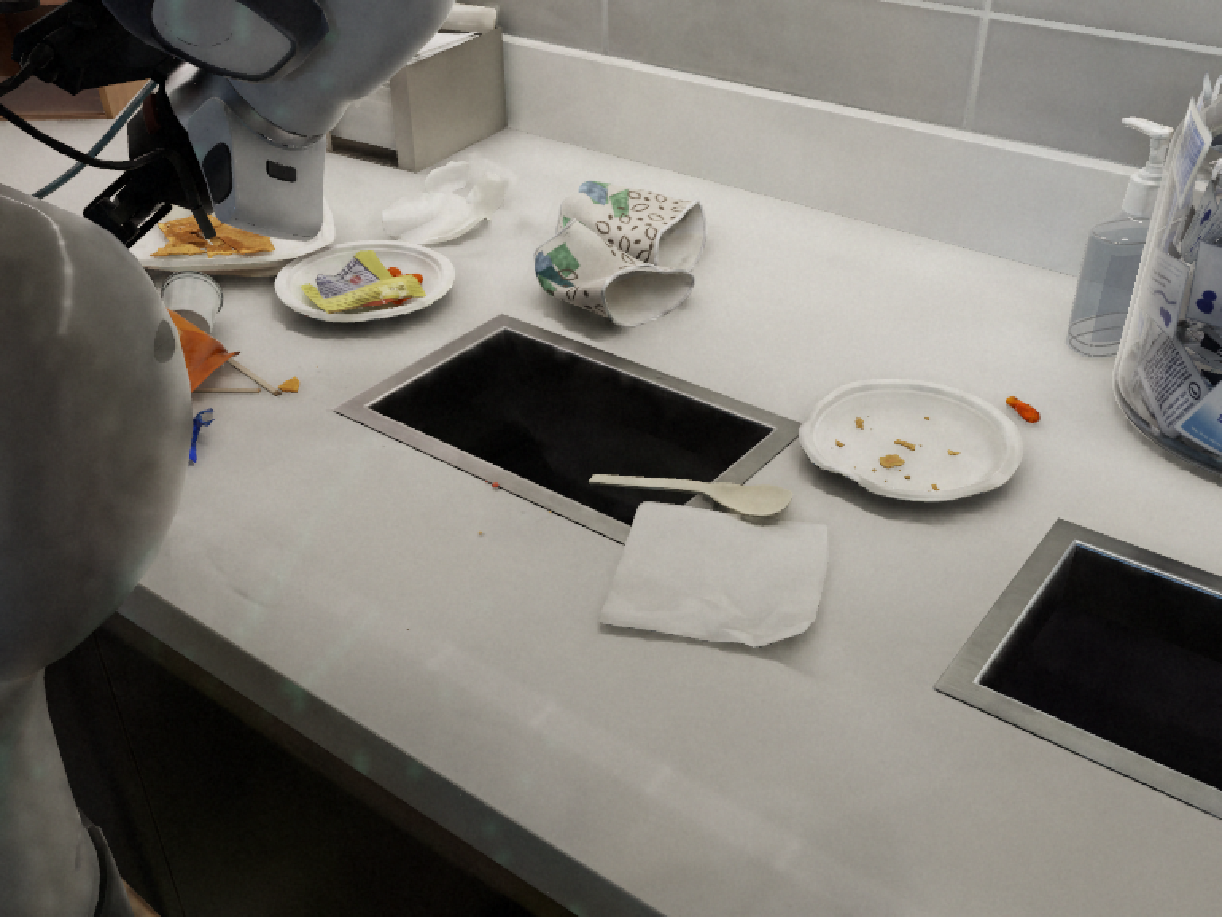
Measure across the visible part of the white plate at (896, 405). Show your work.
Physical span ≈ 14.7 cm
Edge pixels: (800, 427), (1023, 452)
Apparent span = √((1023 − 800)² + (452 − 427)²) = 224 px
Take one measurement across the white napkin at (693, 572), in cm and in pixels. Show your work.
Physical span ≈ 12.2 cm
Edge pixels: (619, 563), (822, 590)
Apparent span = √((822 − 619)² + (590 − 563)²) = 205 px
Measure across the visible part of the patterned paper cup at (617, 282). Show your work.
Physical span ≈ 12.3 cm
Edge pixels: (539, 246), (674, 309)
Apparent span = √((674 − 539)² + (309 − 246)²) = 149 px
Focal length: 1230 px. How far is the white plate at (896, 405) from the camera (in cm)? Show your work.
Depth = focal length × physical span / apparent span = 1230 × 14.7 / 224 = 80.7 cm
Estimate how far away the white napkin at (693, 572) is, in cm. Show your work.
Depth = focal length × physical span / apparent span = 1230 × 12.2 / 205 = 73.2 cm
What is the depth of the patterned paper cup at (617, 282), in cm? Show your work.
Depth = focal length × physical span / apparent span = 1230 × 12.3 / 149 = 101.5 cm
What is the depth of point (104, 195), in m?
0.76
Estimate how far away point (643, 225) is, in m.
1.06
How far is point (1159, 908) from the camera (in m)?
0.55
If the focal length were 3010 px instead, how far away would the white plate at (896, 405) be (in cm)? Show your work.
Depth = focal length × physical span / apparent span = 3010 × 14.7 / 224 = 197.5 cm
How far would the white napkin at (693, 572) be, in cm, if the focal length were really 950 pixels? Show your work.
Depth = focal length × physical span / apparent span = 950 × 12.2 / 205 = 56.5 cm
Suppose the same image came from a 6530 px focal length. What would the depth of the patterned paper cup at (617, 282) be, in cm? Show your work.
Depth = focal length × physical span / apparent span = 6530 × 12.3 / 149 = 539.1 cm
